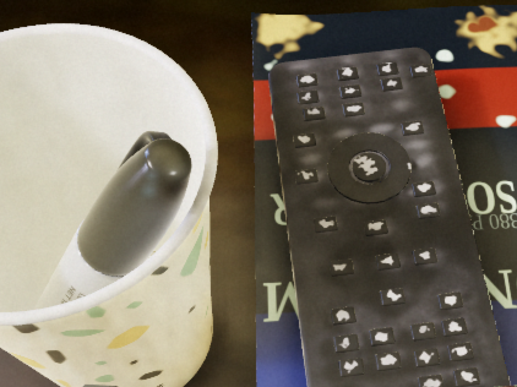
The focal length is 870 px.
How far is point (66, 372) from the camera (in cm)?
25.1
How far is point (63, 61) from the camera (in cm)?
24.5
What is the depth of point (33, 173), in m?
0.275
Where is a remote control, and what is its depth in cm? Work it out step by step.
Location: (337, 135)
Endpoints: (291, 261), (475, 238)
Size in the image = √((475 - 291)² + (261 - 238)²) = 185 px
Real size ≈ 5.7 cm
Depth = focal length × real size / size in the image = 870 × 5.7 / 185 = 26.8 cm
